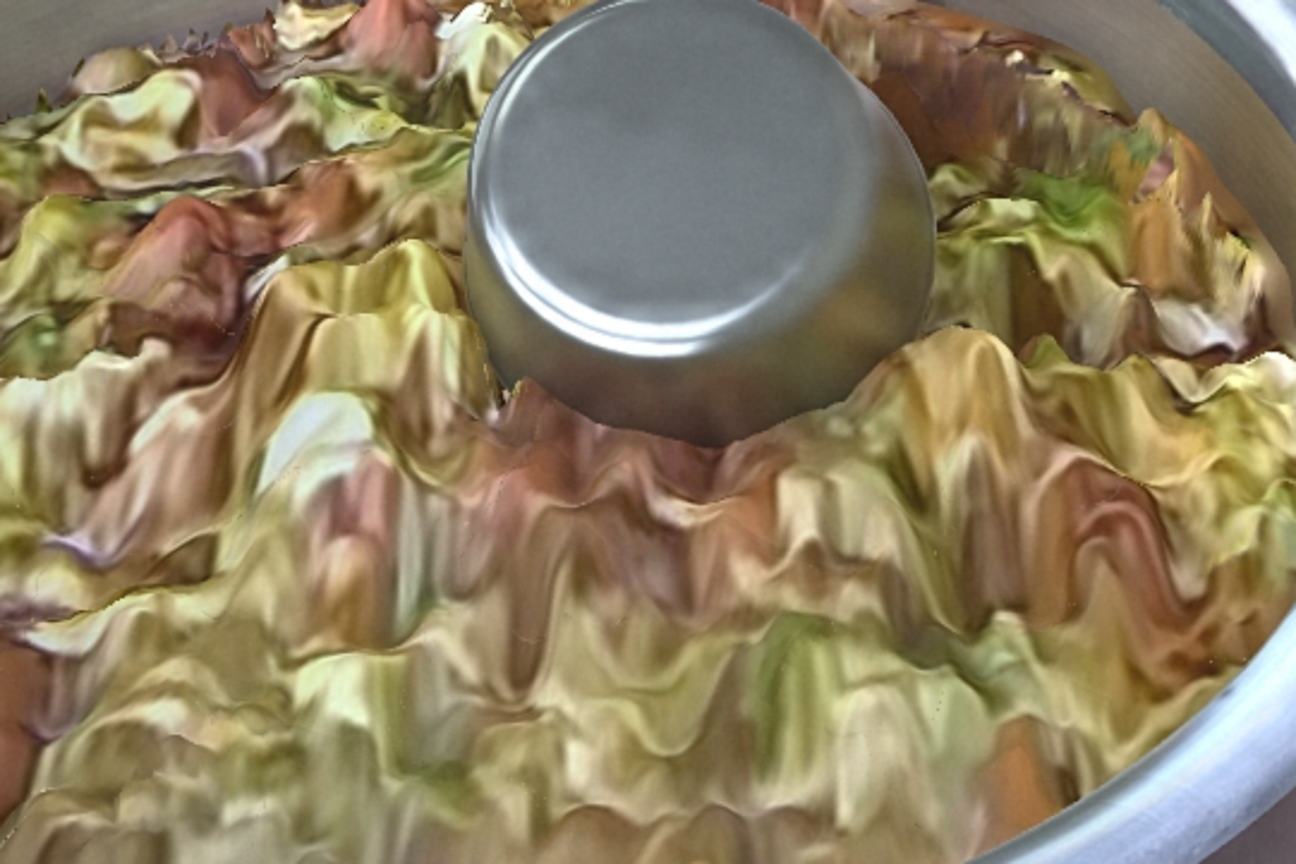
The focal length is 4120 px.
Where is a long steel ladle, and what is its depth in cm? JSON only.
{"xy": [640, 264], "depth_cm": 107.9}
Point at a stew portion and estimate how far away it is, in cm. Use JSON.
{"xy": [1215, 585], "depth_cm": 109.1}
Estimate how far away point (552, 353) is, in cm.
109.1
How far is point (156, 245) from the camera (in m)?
1.158
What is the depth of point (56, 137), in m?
1.208
